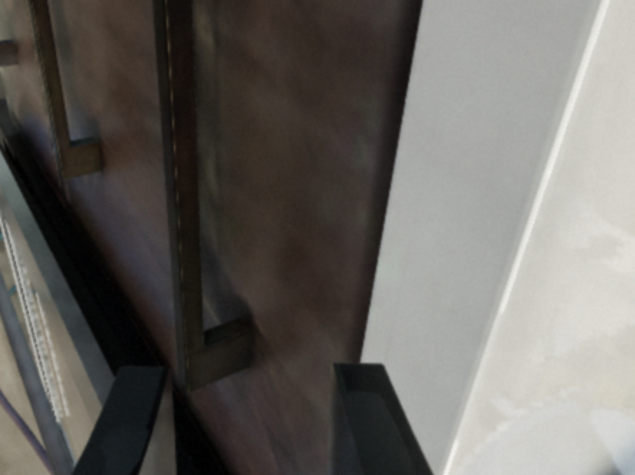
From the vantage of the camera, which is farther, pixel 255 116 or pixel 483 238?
pixel 255 116

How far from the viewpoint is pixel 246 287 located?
26.1 centimetres

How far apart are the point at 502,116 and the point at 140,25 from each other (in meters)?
0.219

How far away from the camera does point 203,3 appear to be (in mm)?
221

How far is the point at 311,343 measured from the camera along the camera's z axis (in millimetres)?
224

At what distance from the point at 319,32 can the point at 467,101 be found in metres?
0.061

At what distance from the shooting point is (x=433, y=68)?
129mm

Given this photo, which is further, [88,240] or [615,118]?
[88,240]

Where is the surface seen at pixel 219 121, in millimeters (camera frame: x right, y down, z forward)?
(-40, -47, 238)

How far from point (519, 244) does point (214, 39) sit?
14.7 cm

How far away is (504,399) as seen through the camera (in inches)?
6.34

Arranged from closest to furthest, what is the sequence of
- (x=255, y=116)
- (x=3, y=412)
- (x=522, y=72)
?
(x=522, y=72)
(x=255, y=116)
(x=3, y=412)

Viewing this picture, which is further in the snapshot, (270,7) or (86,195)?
(86,195)

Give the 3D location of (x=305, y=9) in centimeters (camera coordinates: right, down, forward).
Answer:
(-0.4, -6.5, 17.1)

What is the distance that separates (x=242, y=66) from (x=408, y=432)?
167 millimetres

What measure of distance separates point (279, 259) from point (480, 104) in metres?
0.120

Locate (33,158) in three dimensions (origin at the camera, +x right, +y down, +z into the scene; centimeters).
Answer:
(-34.6, -9.7, 70.0)

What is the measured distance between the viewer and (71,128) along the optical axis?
1.555 feet

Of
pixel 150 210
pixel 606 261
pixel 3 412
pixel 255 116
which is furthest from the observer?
pixel 3 412

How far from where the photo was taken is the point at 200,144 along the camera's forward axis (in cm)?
26.0

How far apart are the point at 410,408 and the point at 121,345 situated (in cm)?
34.6

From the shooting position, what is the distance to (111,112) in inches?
14.32

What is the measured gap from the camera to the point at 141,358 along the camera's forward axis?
1.477 feet
